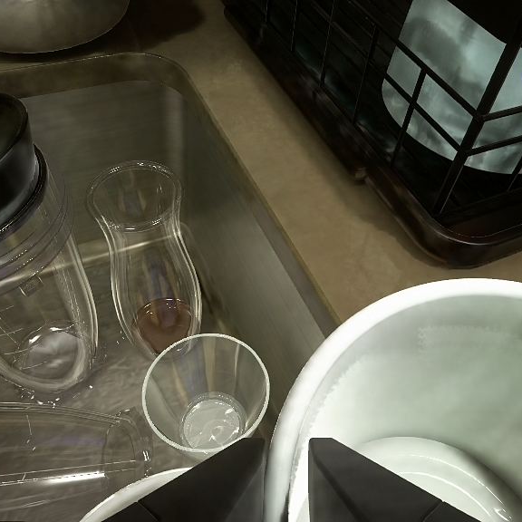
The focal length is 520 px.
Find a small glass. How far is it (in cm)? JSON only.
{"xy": [184, 408], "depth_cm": 36.9}
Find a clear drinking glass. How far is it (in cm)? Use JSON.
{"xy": [140, 251], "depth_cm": 30.2}
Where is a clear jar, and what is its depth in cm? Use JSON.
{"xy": [42, 345], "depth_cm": 31.2}
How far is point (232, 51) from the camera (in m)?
0.35
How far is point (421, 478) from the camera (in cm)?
14.4
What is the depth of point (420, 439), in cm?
14.8
